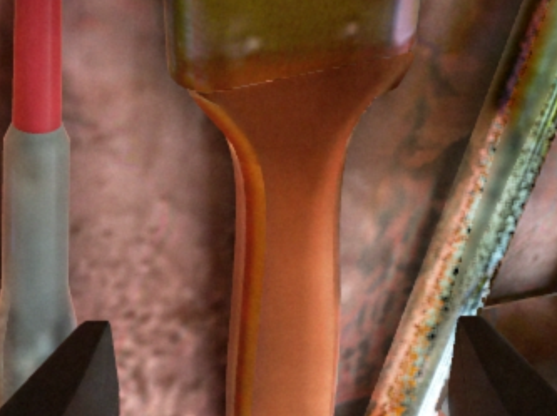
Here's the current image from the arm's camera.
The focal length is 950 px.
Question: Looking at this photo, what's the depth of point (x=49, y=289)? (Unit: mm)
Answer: 134 mm

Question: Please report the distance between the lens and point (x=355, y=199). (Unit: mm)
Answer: 160 mm

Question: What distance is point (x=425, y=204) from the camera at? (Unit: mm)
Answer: 167 mm

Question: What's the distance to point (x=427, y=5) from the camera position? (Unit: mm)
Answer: 143 mm

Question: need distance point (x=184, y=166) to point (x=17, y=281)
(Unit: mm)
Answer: 29 mm

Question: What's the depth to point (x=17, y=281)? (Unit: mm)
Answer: 133 mm

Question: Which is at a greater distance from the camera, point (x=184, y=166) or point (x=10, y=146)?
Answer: Point (x=184, y=166)

